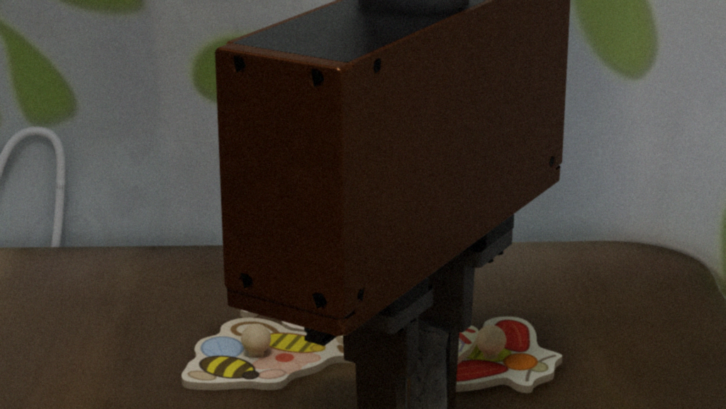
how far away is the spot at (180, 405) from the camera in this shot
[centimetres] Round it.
about 58 centimetres

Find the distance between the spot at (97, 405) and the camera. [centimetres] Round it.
about 58 centimetres

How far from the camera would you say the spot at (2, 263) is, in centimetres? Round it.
about 71 centimetres

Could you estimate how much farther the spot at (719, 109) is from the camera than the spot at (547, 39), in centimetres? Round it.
about 17 centimetres

